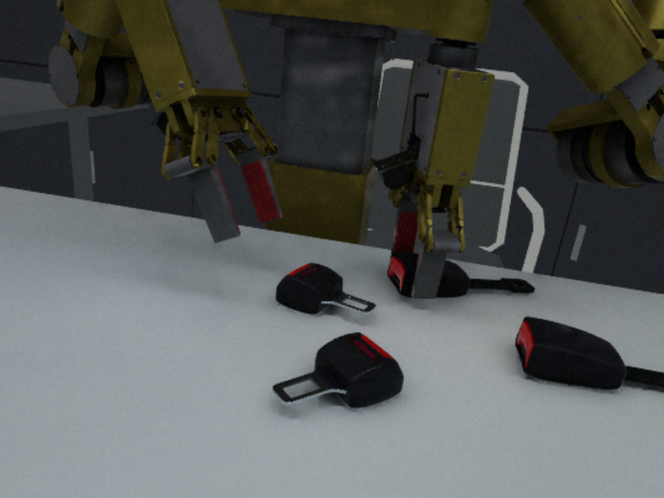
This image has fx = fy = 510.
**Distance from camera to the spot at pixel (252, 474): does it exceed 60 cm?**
nope

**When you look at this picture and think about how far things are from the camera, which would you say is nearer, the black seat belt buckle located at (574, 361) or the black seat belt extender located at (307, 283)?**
the black seat belt buckle

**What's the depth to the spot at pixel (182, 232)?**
roughly 61.8 cm

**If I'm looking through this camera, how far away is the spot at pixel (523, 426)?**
roughly 34.3 cm

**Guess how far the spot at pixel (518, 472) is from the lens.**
roughly 30.4 cm

